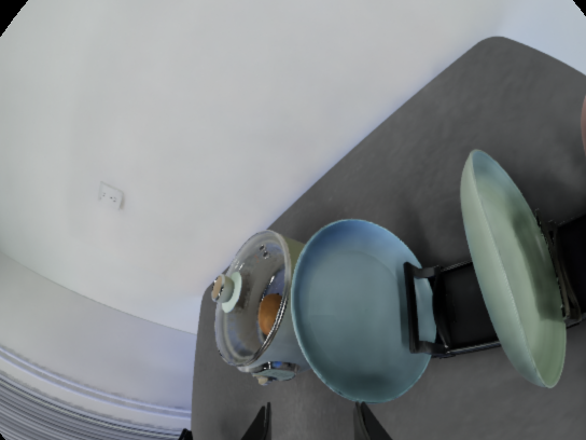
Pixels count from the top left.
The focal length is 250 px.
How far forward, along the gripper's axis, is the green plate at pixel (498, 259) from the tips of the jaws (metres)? About 0.019 metres.
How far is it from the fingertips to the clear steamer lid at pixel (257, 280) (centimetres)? Around 26.3 centimetres, I'd say.
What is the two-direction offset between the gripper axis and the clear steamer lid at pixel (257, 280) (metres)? Shift 0.066 metres to the left and 0.075 metres down.
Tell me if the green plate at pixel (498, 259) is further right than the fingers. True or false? true
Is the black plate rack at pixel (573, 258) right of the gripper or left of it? Right, no doubt.
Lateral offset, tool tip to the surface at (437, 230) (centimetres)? My estimate is 19.3 centimetres to the right.
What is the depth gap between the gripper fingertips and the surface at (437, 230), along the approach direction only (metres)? It's 0.243 metres.
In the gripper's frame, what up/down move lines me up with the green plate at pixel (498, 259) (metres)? The gripper should go 0.064 metres up.
